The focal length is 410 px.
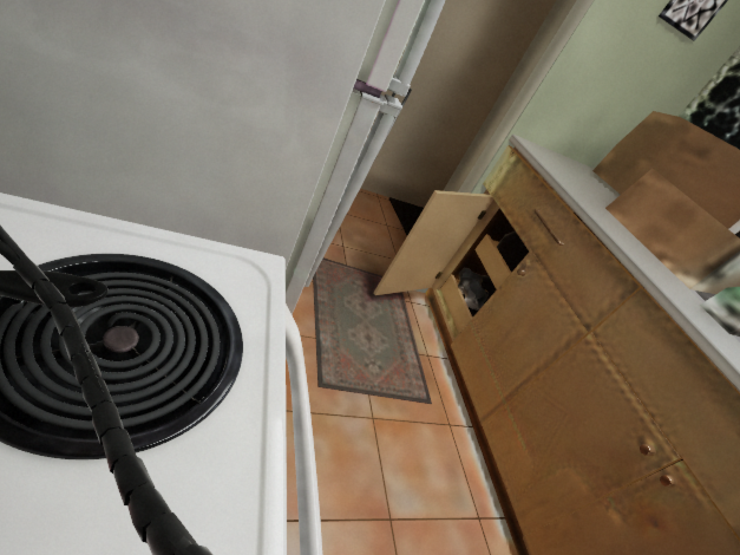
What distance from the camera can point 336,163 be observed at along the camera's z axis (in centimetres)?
73.8

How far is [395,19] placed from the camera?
60.1 centimetres

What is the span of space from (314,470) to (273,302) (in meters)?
0.206

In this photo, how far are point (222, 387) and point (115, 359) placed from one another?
12.2 cm

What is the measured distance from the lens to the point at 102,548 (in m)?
0.280

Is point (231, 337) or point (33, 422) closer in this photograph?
point (33, 422)

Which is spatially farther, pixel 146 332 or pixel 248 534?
pixel 146 332

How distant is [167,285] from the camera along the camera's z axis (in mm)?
463

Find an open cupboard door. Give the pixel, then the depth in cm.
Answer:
(456,220), 185.0 cm

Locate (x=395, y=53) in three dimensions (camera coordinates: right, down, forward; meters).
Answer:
(0.037, -0.342, 0.632)

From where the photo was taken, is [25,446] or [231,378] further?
[231,378]

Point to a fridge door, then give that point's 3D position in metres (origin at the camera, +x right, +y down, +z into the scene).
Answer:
(355, 170), at (-0.031, -0.202, 0.777)

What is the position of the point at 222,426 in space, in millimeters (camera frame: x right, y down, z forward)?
(-142, 143, 379)

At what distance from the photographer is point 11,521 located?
269 mm

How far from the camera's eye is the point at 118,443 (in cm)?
12.0

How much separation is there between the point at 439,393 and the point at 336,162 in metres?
1.352

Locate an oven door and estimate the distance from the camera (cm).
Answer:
[303,459], 45.9 cm

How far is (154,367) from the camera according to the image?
38.5 cm

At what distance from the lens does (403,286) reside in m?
2.048

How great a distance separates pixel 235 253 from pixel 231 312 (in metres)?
0.109
